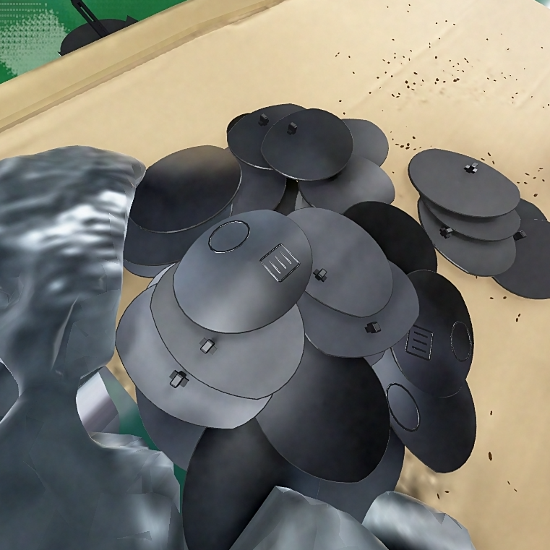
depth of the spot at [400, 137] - 0.16 m
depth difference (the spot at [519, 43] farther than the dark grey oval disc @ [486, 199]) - 0.08 m
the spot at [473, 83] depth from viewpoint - 0.19 m
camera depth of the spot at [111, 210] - 0.08 m
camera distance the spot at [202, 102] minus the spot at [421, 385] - 0.05 m
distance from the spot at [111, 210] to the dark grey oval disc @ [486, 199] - 0.21 m
